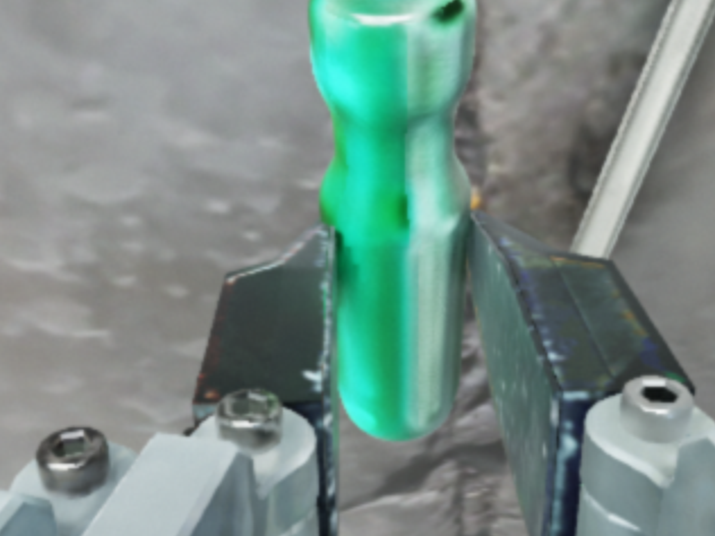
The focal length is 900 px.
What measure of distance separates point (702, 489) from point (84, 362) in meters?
0.210

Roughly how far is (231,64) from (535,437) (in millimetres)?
118

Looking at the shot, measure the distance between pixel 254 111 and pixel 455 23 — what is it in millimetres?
95

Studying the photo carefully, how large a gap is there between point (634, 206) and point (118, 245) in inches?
4.87

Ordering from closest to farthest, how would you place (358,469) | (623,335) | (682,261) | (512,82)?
(623,335), (512,82), (682,261), (358,469)

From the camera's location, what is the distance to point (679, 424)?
67 mm

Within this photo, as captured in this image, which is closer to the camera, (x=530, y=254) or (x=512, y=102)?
(x=530, y=254)

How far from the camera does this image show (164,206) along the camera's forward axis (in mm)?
206

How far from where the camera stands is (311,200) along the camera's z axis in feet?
0.680

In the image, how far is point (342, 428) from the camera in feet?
0.901

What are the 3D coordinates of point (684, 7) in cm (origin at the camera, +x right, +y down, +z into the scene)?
(5.9, -4.7, 16.6)

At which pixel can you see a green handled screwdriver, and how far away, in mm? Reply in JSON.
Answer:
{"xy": [383, 5], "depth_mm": 98}

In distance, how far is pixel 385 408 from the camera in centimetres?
14.5

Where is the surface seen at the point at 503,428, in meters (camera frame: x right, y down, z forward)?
(0.017, 0.018, 0.103)

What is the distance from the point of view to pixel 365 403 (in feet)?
0.479

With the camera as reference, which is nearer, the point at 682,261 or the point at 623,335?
the point at 623,335

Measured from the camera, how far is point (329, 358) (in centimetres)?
8.3

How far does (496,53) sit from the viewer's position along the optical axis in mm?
185
